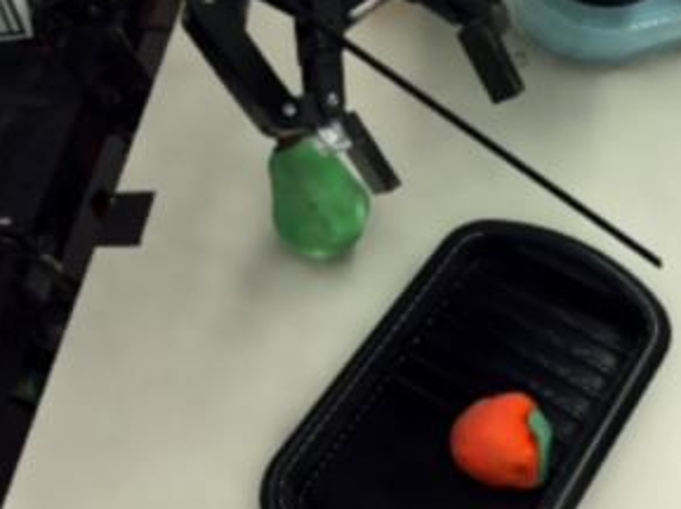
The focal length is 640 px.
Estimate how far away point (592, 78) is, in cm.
50.1
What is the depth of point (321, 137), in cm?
26.9
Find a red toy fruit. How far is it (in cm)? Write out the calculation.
Pixel: (510, 437)
Edge pixels: (450, 440), (551, 440)
Size in the image = 551 - 450 = 101 px
Real size ~ 5.4 cm
Depth = focal length * real size / size in the image = 640 * 5.4 / 101 = 34.2 cm
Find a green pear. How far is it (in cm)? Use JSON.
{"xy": [314, 222], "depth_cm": 40.9}
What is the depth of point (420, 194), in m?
0.467
